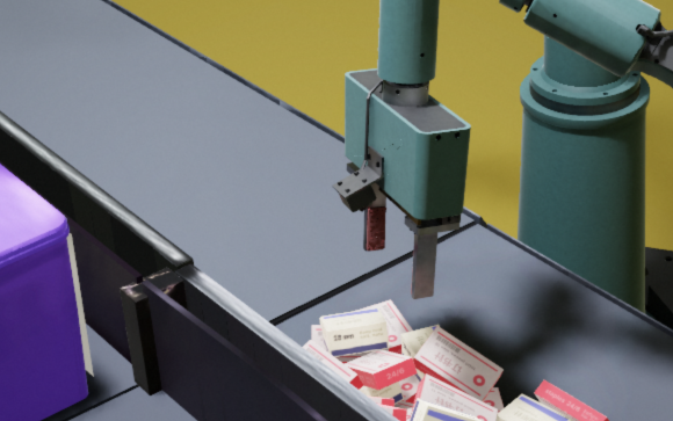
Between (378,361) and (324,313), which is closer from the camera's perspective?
(378,361)

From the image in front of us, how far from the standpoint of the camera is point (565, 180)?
1.965 meters

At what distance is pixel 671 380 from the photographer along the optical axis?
4.590ft

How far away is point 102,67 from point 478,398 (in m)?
0.824

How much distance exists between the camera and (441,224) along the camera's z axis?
125.4cm

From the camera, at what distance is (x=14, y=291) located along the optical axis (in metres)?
1.320

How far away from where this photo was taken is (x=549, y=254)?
2.031m

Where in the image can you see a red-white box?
(385, 371)

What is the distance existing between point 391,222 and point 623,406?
1.187ft

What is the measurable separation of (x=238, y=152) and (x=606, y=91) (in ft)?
1.523

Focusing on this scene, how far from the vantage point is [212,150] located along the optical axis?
5.860ft

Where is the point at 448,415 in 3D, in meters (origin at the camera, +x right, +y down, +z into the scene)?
(0.089, 0.163, 1.268)

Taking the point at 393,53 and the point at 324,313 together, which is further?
the point at 324,313

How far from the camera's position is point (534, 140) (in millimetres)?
1972

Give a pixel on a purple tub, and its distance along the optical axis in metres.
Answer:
[15,329], 1.339 metres

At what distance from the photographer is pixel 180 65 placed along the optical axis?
1.967m

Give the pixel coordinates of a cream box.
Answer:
(357, 336)

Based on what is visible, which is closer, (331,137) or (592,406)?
(592,406)

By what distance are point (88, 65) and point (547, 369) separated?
81.7cm

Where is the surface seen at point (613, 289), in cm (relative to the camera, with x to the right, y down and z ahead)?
(35.4, 10.1, 204.6)
